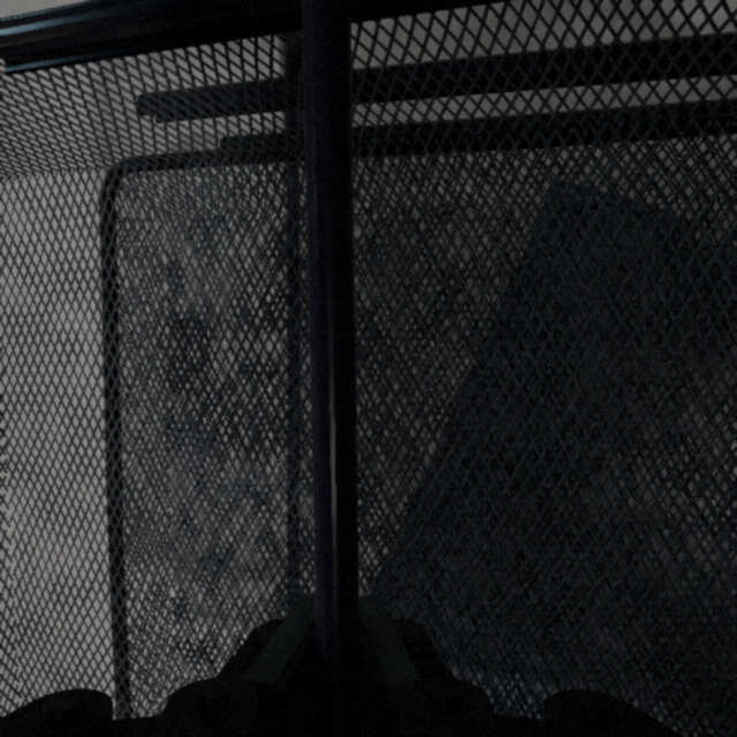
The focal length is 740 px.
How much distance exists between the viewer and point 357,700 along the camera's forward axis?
0.118m

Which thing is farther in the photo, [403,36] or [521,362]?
[403,36]

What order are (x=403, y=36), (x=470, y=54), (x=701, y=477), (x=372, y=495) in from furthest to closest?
(x=403, y=36), (x=701, y=477), (x=372, y=495), (x=470, y=54)

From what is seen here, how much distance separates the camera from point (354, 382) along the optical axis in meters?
0.112

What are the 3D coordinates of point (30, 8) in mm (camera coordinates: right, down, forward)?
(-199, -212, 433)

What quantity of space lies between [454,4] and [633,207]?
0.060 metres

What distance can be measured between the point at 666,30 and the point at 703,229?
210 millimetres

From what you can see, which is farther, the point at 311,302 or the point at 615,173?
the point at 615,173

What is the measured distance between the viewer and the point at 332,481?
112 millimetres

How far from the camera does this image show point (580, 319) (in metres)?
0.346

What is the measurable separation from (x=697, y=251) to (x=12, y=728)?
0.151 metres

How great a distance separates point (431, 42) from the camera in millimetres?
356

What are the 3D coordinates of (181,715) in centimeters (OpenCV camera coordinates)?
(-2.4, 4.5, 9.5)

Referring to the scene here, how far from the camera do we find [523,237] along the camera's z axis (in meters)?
0.173

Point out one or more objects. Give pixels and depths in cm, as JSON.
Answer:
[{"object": "black mesh file tray", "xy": [311, 97], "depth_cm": 10.6}]

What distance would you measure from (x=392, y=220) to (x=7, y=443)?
15.8cm

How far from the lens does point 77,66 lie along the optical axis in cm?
42.6

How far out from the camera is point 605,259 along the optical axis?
0.167 metres
